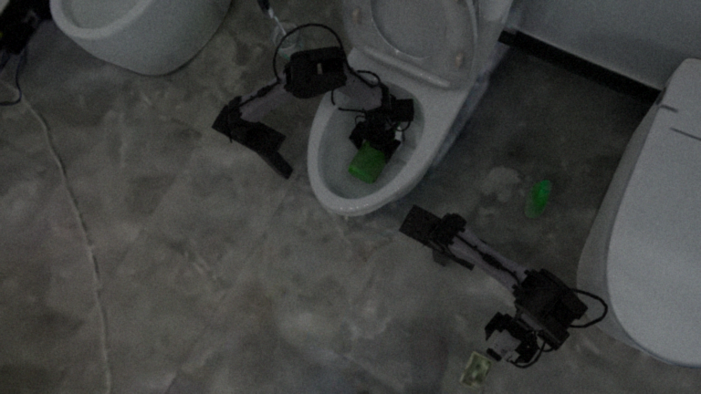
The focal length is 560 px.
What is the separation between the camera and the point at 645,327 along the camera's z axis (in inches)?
48.87

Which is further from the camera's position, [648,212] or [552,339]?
[552,339]

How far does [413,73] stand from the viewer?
153.6 centimetres

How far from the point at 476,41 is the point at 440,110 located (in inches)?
10.32

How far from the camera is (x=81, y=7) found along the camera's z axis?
6.285 ft

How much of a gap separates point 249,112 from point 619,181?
0.971 metres

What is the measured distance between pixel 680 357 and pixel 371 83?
0.932 m

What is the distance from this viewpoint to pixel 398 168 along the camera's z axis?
1684 millimetres

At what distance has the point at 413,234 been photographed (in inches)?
56.46

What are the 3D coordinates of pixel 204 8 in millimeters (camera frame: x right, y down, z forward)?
(-505, -650, 1937)

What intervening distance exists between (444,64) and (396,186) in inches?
13.42

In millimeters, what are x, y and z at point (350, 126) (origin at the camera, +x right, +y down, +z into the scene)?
(1, -215, 1704)

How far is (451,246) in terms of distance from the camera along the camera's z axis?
1266 millimetres

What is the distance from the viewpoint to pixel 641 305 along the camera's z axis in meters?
1.251

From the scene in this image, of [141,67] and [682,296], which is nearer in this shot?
[682,296]

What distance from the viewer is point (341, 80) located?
4.127ft

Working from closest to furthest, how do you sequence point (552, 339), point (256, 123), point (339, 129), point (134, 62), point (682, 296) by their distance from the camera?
point (682, 296), point (552, 339), point (256, 123), point (339, 129), point (134, 62)
